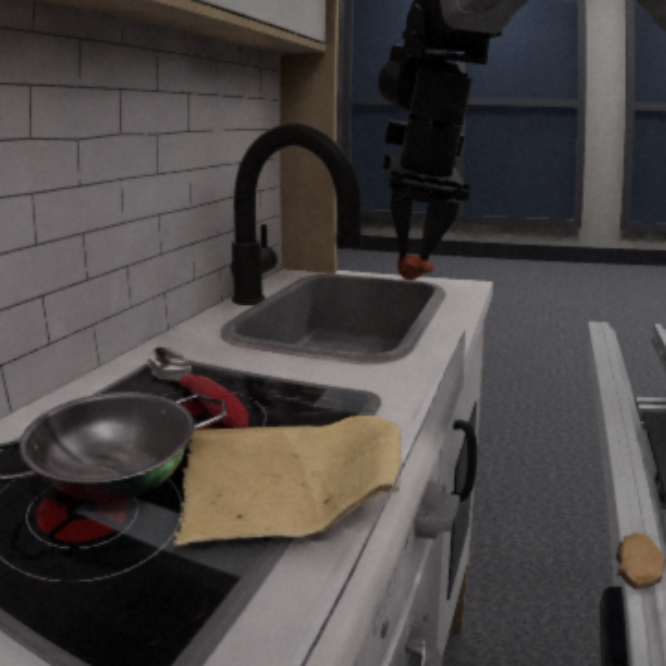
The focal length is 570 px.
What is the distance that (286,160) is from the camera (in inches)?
27.79

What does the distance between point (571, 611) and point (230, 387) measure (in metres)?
0.840

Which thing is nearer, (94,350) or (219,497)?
(219,497)

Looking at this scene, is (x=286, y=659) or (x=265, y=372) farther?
(x=265, y=372)

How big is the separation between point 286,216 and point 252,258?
0.153 metres

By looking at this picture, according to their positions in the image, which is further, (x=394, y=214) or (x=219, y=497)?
(x=394, y=214)

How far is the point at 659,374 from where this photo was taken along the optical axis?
175.3cm

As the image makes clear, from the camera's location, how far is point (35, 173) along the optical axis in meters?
0.358

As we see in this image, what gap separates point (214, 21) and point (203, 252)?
0.237 metres

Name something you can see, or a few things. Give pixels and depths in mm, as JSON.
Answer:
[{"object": "metal pot", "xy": [114, 447], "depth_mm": 330}, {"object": "spoon", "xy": [162, 367], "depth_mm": 441}, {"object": "yellow cloth", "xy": [304, 466], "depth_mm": 313}]

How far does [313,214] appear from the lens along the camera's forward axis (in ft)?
2.352

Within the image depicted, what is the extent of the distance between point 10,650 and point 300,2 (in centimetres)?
62.4

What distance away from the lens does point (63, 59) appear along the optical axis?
0.353m

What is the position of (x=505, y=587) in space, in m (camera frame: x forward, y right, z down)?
(0.992, 0.303, 0.504)

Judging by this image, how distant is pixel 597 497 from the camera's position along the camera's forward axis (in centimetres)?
120.7

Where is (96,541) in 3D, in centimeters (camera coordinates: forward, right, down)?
(25.3, -11.5, 10.6)

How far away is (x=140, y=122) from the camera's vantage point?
1.481ft

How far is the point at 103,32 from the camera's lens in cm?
38.2
